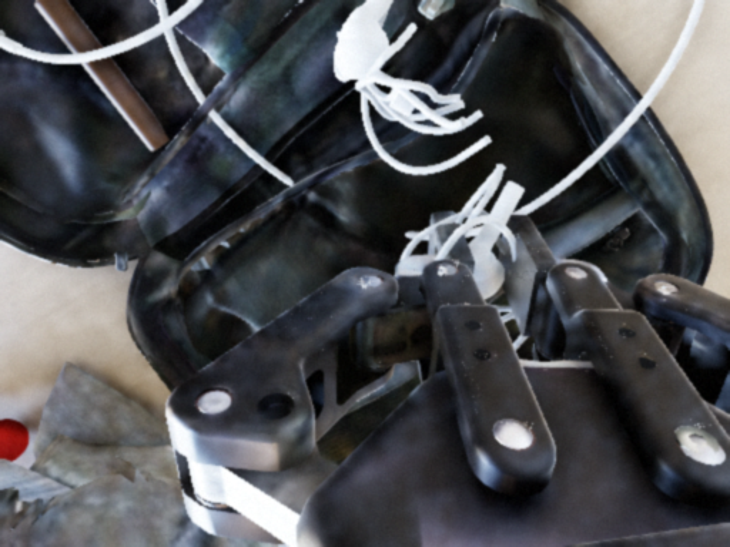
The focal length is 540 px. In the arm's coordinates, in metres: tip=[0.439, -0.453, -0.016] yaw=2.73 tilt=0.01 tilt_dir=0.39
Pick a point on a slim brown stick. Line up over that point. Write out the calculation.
Slim brown stick: at (137, 121)
Going straight down, the gripper lands at: (460, 193)
Offset right in the picture: about -0.123 m
Offset up in the picture: about 0.024 m
Picture right, in the arm's axes = (cos(yaw), sin(yaw)) = (cos(2.73), sin(2.73)) = (-0.916, 0.400)
Picture up, in the arm's axes = (-sin(yaw), cos(yaw)) = (-0.400, -0.916)
Move = offset right * picture right + offset up * picture up = -0.123 * (-0.916, 0.400) + 0.024 * (-0.400, -0.916) = (0.103, -0.071) m
Target = tip + move = (0.439, -0.453) + (0.103, -0.071) = (0.542, -0.524) m
Length of the move = sqrt(0.103^2 + (-0.071)^2) = 0.125 m
Lined up before moving (within 0.02 m)? 0.125 >= 0.02, so no
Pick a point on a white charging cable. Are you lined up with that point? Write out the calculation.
White charging cable: at (146, 36)
Going straight down, the gripper lands at: (460, 193)
Offset right in the picture: about -0.110 m
Offset up in the picture: about 0.055 m
Picture right, in the arm's axes = (cos(yaw), sin(yaw)) = (cos(2.73), sin(2.73)) = (-0.916, 0.400)
Picture up, in the arm's axes = (-sin(yaw), cos(yaw)) = (-0.400, -0.916)
Move = offset right * picture right + offset up * picture up = -0.110 * (-0.916, 0.400) + 0.055 * (-0.400, -0.916) = (0.079, -0.094) m
Target = tip + move = (0.439, -0.453) + (0.079, -0.094) = (0.518, -0.547) m
Length of the move = sqrt(0.079^2 + (-0.094)^2) = 0.123 m
Lined up (within 0.02 m)? 0.123 >= 0.02, so no
